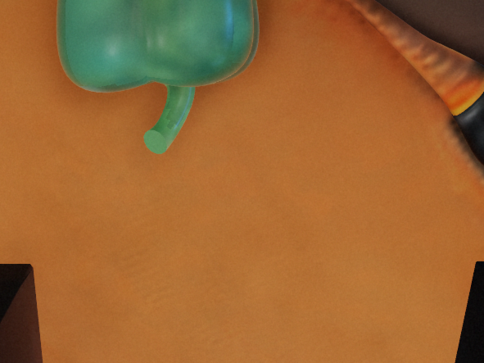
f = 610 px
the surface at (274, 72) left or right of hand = right
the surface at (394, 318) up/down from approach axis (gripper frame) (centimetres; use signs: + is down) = 7.9
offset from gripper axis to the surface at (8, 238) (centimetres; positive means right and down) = -7.1, 5.0
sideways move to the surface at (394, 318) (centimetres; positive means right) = 5.3
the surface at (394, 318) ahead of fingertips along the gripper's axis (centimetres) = 9.7
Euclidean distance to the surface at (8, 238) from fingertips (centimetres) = 13.2
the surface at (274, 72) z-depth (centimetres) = 17.5
